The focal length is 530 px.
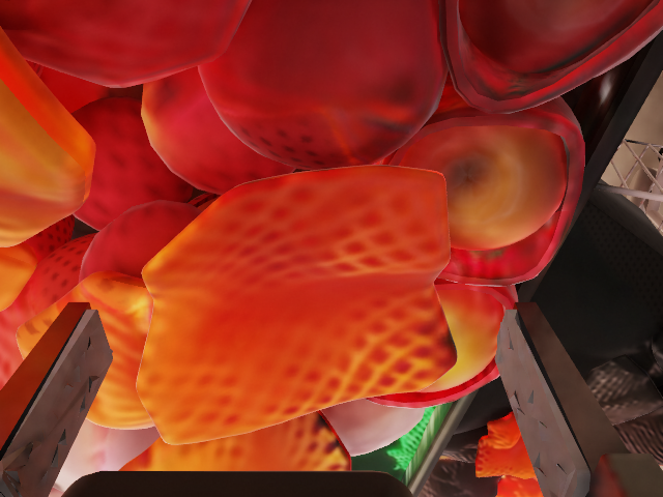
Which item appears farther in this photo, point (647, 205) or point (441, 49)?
point (647, 205)

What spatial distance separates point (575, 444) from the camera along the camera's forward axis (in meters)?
0.082

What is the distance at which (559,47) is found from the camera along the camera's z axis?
5.41 inches

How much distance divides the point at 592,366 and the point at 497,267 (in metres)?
0.424

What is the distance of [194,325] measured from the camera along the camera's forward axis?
0.500ft

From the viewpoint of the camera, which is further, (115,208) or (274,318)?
(115,208)

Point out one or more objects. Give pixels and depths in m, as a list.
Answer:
- orange foam net (332, 296): 0.168 m

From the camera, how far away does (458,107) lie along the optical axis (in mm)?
160

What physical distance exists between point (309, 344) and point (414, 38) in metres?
0.098

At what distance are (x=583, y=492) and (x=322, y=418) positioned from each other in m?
0.151

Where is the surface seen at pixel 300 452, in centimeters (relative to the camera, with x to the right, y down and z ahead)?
(-1.3, 8.7, 22.4)

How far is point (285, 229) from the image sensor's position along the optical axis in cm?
13.2

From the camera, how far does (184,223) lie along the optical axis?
0.574ft

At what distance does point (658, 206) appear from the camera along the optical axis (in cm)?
103.1

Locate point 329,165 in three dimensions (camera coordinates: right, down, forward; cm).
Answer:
(0.0, -2.5, 15.6)

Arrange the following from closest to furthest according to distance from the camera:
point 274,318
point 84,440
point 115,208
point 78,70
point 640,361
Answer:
point 78,70 < point 274,318 < point 115,208 < point 84,440 < point 640,361

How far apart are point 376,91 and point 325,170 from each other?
0.026 meters

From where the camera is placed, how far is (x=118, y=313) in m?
0.156
